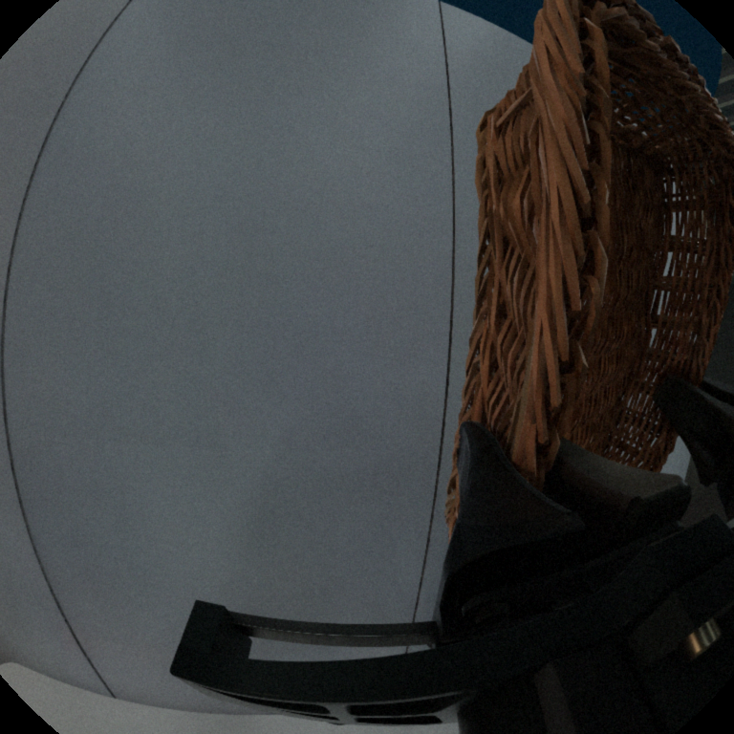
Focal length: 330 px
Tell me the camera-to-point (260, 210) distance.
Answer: Around 22.4 centimetres.
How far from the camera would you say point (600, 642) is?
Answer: Around 2.4 centimetres.
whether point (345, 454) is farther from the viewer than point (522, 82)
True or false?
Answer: True.
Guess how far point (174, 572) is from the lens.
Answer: Around 21.6 centimetres.
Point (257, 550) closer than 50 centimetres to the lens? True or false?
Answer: True.
